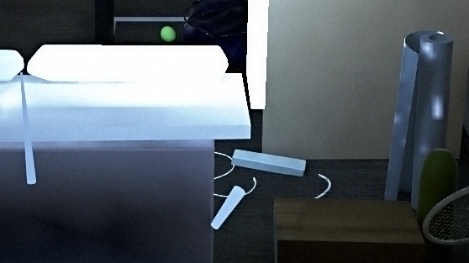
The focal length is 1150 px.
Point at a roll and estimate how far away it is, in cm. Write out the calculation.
Position in the image: (414, 128)
Edge pixels: (395, 116), (447, 123)
Apparent size = sqrt((447 - 395)**2 + (123 - 116)**2) = 52 px
True size ~ 16.1 cm
Distance = focal length * true size / apparent size = 1150 * 16.1 / 52 = 356.1 cm
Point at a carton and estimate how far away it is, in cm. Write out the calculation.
Position in the image: (318, 255)
Edge pixels: (274, 247), (425, 247)
Apparent size = 425 - 274 = 151 px
True size ~ 40.5 cm
Distance = focal length * true size / apparent size = 1150 * 40.5 / 151 = 308.4 cm
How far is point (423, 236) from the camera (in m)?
3.266
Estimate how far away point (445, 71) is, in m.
3.391
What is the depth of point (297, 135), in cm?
382.6
